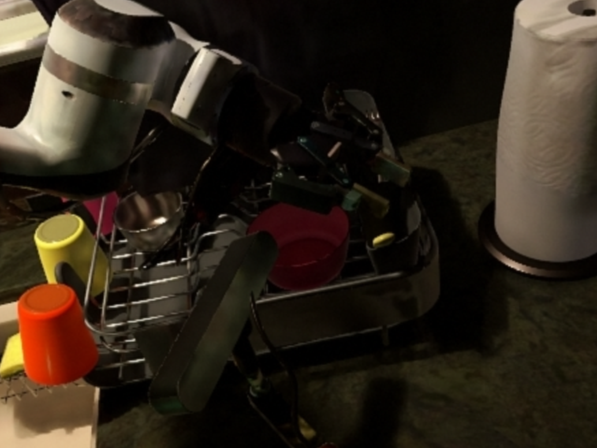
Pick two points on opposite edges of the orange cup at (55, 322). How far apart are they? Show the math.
Actual size: about 10.3 cm
Opposite edges: (50, 284), (64, 383)
Size in pixels = sqrt((64 - 50)^2 + (383 - 284)^2) = 100 px
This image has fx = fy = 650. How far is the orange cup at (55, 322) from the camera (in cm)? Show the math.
Depth = focal length * actual size / size in pixels = 650 * 10.3 / 100 = 67.0 cm
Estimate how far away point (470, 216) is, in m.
0.855
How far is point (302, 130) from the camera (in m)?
0.623
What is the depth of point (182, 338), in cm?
49.0
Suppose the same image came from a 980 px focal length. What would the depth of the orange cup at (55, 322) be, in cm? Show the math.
Depth = focal length * actual size / size in pixels = 980 * 10.3 / 100 = 100.9 cm
